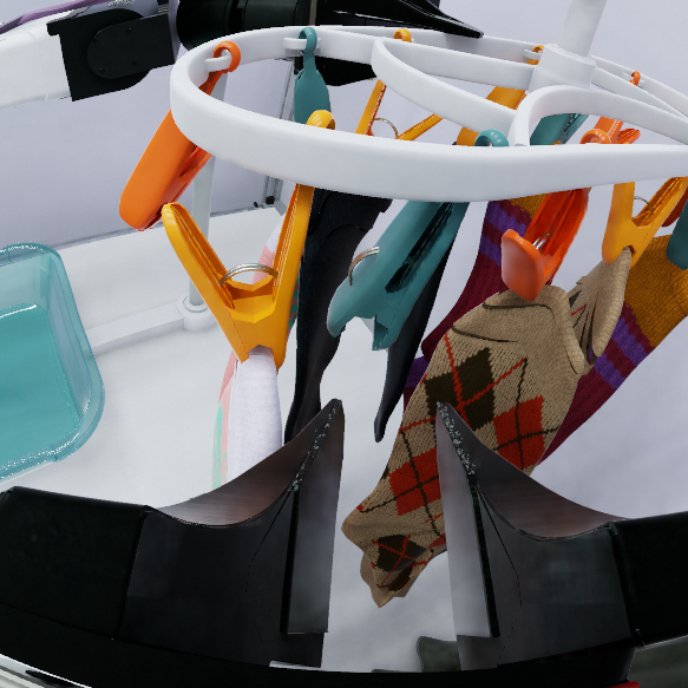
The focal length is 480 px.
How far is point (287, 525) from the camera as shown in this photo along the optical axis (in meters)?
0.081

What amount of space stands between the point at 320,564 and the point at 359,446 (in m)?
0.515

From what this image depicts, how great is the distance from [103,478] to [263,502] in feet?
1.700

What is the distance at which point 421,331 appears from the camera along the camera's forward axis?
0.333 metres

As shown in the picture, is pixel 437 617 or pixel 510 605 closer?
pixel 510 605

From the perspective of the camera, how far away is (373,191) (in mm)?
97

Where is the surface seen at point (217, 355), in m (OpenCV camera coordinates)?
(-0.176, 0.016, 0.660)

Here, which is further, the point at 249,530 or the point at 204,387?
the point at 204,387

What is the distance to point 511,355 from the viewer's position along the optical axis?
0.188 meters

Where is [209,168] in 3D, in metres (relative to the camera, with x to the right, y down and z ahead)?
(-0.153, -0.194, 0.503)

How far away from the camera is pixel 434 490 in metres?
0.252

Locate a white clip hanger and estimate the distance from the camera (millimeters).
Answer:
(568, 72), 155 millimeters

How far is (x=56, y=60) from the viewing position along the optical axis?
0.775 feet

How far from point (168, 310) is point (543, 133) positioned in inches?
21.79

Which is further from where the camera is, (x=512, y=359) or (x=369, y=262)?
(x=512, y=359)

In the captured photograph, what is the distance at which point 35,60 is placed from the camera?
0.232m

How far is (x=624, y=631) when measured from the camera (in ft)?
0.087

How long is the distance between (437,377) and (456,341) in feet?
0.068
